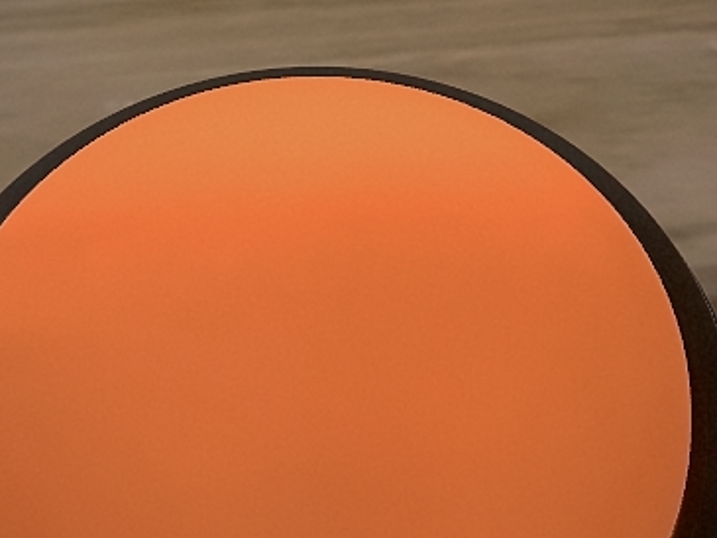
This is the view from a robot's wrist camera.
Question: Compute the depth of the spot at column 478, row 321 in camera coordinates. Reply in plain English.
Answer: The distance from the camera to the spot at column 478, row 321 comes out to 4 in.

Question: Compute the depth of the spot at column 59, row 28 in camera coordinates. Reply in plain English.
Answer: The distance from the camera to the spot at column 59, row 28 comes out to 7 in.

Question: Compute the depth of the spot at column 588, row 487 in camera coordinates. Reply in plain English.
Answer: The distance from the camera to the spot at column 588, row 487 comes out to 4 in.

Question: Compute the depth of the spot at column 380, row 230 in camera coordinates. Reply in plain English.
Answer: The distance from the camera to the spot at column 380, row 230 comes out to 5 in.

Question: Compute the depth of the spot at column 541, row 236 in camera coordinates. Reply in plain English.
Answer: The distance from the camera to the spot at column 541, row 236 comes out to 5 in.

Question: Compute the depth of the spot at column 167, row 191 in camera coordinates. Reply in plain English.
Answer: The distance from the camera to the spot at column 167, row 191 comes out to 5 in.

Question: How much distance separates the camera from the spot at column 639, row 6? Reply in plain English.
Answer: The estimated depth of the spot at column 639, row 6 from the camera is 7 in.

